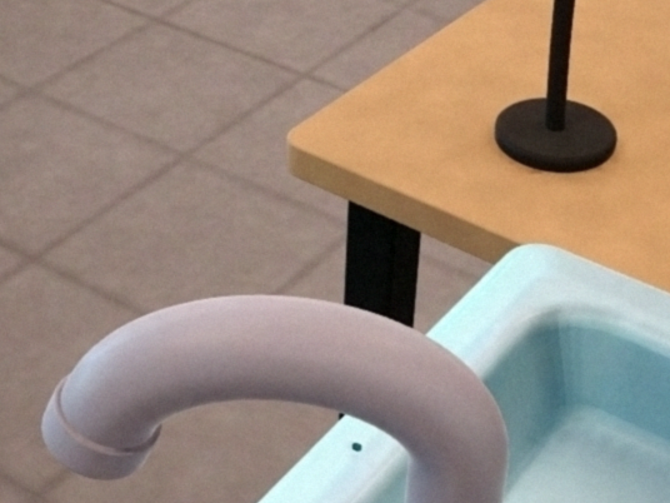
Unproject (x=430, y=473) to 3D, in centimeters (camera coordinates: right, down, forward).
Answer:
(1.8, 4.1, 25.3)

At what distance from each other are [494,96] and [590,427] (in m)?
0.356

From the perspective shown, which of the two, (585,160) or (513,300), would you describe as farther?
(585,160)

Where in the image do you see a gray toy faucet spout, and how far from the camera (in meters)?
(354, 352), 0.240 meters

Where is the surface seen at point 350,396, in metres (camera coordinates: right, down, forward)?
(0.003, 0.025, 0.241)

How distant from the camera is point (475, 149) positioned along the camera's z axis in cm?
80.0

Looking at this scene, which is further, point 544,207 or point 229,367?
point 544,207

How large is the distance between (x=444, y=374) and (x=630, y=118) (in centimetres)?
62.0

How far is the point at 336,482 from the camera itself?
0.432 meters

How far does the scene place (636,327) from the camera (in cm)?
50.0

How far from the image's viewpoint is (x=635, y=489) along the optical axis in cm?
50.9

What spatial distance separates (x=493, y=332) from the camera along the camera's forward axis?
1.618ft

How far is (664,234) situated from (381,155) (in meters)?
0.166

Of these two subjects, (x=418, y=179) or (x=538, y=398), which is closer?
(x=538, y=398)

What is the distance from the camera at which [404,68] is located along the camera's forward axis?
875mm

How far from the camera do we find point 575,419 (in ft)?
1.754

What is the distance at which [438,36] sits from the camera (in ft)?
2.987

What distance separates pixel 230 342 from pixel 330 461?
20.6 cm
